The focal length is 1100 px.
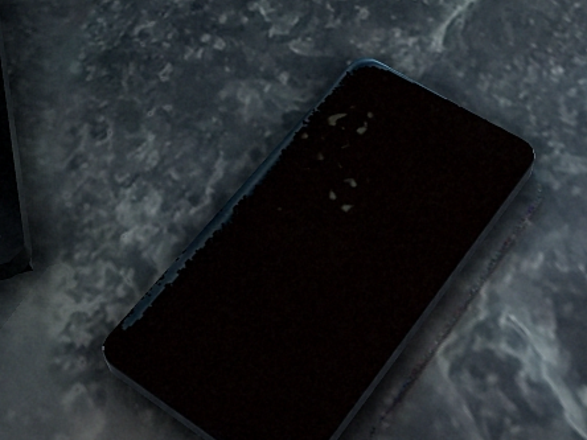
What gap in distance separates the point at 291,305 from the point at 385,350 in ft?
0.12

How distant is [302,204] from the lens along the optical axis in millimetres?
415

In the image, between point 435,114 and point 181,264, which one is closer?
point 181,264

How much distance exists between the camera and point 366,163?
1.390 feet

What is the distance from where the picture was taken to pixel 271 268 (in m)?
0.40

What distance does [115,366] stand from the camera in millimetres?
385

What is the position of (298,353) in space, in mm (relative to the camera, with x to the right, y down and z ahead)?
(2, 47, 383)

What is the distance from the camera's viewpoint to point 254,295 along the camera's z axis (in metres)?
0.40

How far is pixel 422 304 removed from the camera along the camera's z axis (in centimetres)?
39.1

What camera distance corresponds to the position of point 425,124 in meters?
0.43

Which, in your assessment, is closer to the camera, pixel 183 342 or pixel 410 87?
pixel 183 342

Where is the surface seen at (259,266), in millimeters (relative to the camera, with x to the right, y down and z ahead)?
(-12, 17, 402)

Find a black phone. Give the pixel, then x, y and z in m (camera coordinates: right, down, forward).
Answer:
[361,181], at (0.026, -0.015, 0.419)

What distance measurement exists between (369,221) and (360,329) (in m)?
0.04

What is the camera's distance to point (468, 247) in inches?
15.86

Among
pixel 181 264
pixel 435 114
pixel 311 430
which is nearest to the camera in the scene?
pixel 311 430

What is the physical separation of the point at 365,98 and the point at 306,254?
0.07 m

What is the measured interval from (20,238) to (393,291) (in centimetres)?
13.5
